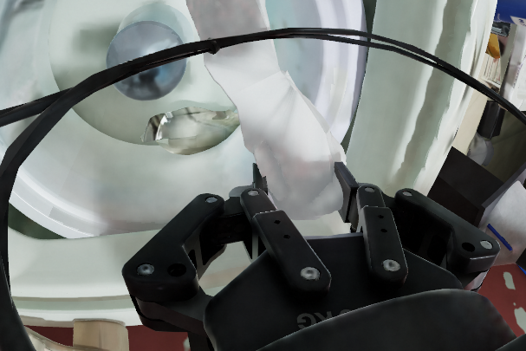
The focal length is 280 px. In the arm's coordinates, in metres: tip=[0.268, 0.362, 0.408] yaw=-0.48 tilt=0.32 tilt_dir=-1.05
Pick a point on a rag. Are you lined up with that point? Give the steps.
Rag: pixel (187, 138)
Where the gripper would land: (206, 54)
Error right in the picture ≈ -0.055 m
Error up in the picture ≈ -0.123 m
Picture right, in the arm's axes = (cos(yaw), sin(yaw)) = (cos(-0.48), sin(-0.48)) = (0.887, -0.462)
Picture up, in the arm's axes = (-sin(yaw), cos(yaw)) = (0.462, 0.887)
Move = error right · picture right + error up · picture up = -0.055 · (0.887, -0.462) + (-0.123) · (0.462, 0.887) = (-0.106, -0.084) m
Goal = tip + move = (0.268, 0.362) + (-0.106, -0.084) = (0.162, 0.278) m
Distance to move = √((-0.106)² + (-0.084)²) = 0.135 m
Lined up (within 0.02 m)? 0.135 ≥ 0.02, so no
